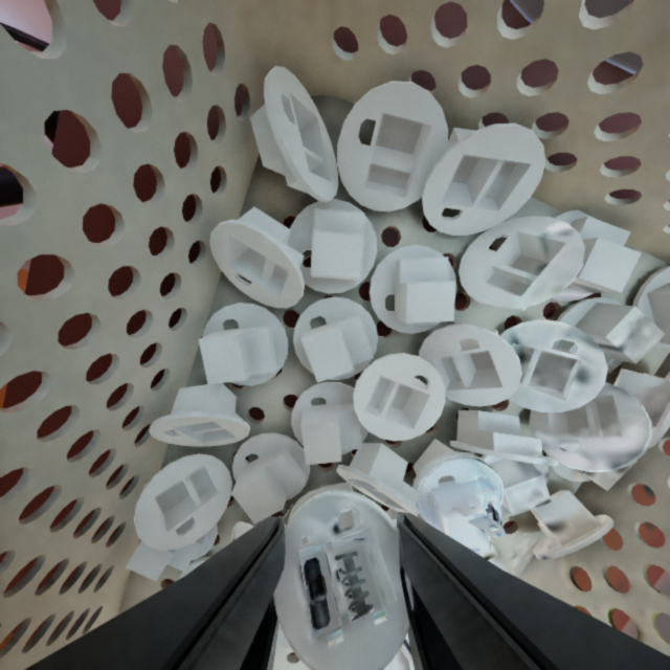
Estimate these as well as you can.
distance from camera to the surface at 266,314 in cm? No need to be exact.

10

The surface at 273,355: more than 20 cm from the lens or not? Answer yes or no.

No.

Depth to the surface at 311,143, please. Give it in cm. No need to be exact.

8

Along the viewing direction, how far away is the surface at 445,222 in cm? No need to be exact.

9

